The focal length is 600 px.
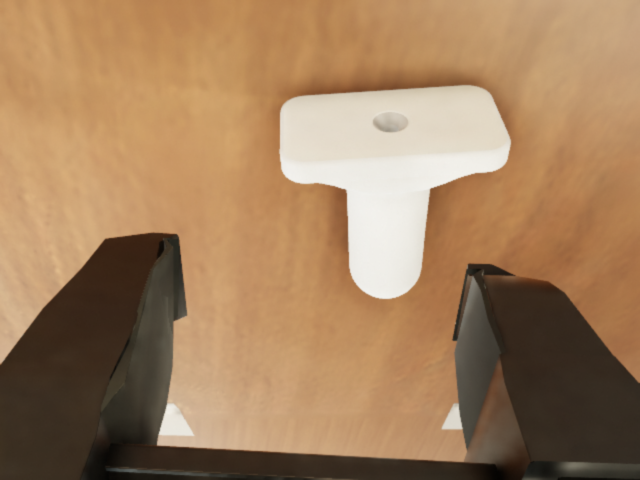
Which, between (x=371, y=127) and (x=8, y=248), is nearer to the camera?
(x=371, y=127)

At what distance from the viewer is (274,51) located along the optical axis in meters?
0.131

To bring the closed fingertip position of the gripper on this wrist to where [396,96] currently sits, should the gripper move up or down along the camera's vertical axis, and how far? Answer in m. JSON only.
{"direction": "up", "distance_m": 0.039}

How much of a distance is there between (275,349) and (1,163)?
9.9 cm

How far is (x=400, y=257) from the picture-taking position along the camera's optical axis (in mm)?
146

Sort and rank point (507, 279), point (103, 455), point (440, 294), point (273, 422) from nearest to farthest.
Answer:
point (103, 455) → point (507, 279) → point (440, 294) → point (273, 422)

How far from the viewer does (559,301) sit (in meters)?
0.089

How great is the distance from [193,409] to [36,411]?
158 mm

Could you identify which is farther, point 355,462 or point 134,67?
point 134,67

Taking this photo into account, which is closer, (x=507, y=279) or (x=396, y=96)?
(x=507, y=279)

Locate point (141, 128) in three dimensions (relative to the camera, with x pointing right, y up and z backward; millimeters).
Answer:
(-42, 26, -143)

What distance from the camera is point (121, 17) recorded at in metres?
0.125

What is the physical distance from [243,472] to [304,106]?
0.084 m

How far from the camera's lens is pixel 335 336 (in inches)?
7.75

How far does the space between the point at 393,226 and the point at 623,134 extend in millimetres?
63

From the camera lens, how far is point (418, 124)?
0.127 metres

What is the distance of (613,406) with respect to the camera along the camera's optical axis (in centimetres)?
7.1

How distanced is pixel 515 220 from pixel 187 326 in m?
0.105

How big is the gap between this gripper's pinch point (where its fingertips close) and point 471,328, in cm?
2.9

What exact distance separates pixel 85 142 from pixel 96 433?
93 mm

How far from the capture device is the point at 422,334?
0.648 ft

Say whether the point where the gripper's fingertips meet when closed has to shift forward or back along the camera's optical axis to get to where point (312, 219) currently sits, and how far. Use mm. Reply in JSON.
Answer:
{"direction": "forward", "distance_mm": 53}

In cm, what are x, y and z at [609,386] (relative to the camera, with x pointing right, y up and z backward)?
(3.6, -1.8, -7.4)

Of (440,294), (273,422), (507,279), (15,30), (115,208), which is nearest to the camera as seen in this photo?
(507,279)

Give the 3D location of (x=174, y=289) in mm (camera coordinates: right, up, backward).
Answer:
(-26, -9, -106)

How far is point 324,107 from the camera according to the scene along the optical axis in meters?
0.133

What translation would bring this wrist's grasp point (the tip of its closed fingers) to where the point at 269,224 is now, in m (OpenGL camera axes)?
(-0.014, 0.011, -0.054)
